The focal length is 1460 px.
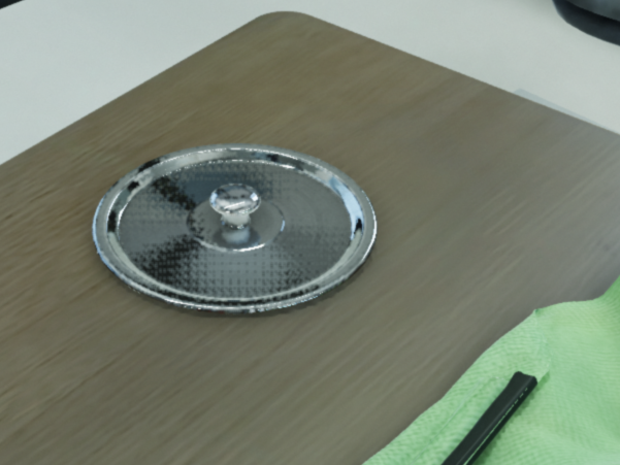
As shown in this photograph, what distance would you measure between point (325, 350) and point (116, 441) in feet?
0.242

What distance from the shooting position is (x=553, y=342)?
45.0cm

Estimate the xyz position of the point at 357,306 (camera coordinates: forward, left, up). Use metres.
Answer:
(0.474, -0.015, -0.024)

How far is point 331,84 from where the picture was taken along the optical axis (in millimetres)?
587

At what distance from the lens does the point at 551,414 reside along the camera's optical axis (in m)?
0.418

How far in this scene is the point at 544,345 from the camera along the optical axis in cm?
44.5

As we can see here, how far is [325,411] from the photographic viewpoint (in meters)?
0.434

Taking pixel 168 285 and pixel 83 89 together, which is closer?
pixel 168 285

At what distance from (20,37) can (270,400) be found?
67.93 inches

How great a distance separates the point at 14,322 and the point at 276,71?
17.9 cm

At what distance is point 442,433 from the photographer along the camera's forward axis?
1.348ft

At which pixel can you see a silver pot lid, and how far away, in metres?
(273, 236), 0.500 metres

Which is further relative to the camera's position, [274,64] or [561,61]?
[561,61]

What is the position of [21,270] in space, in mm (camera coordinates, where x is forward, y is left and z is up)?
(486, 96, -13)

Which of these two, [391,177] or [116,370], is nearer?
[116,370]

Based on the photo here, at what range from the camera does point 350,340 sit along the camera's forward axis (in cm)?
46.0

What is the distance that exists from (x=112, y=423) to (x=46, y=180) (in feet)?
0.426

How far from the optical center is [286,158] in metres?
0.539
